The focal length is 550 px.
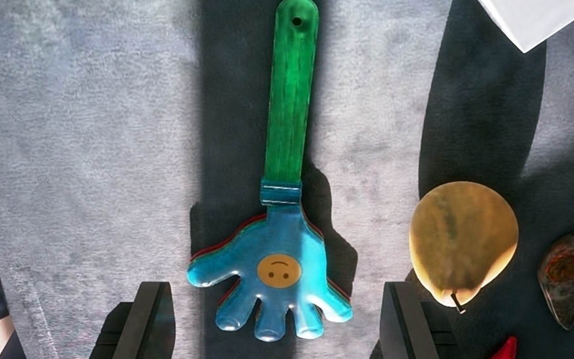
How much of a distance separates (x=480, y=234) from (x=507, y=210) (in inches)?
1.50

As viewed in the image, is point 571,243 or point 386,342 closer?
point 386,342

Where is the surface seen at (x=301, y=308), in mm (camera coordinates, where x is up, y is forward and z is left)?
(-101, 424, -11)

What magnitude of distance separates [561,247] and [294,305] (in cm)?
20.3

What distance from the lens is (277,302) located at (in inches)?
16.57

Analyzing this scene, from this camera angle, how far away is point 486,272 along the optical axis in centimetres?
33.3

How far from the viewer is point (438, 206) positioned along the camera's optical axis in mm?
354

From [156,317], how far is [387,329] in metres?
0.06

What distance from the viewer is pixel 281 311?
42.6cm

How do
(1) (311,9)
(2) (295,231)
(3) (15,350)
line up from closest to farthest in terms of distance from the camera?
1. (1) (311,9)
2. (2) (295,231)
3. (3) (15,350)

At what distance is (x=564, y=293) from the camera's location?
41.8 centimetres

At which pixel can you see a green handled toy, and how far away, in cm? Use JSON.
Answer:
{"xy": [275, 263], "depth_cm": 40.1}

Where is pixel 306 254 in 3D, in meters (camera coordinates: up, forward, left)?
(-0.054, 0.397, -0.014)

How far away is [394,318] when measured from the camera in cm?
13.2

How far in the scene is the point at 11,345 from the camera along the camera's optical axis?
726 millimetres

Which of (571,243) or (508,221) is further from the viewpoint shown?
(571,243)

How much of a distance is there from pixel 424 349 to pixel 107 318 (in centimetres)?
7.6

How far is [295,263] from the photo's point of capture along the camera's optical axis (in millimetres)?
401

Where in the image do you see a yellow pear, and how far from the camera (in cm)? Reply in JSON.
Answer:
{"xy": [460, 233], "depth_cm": 33.6}
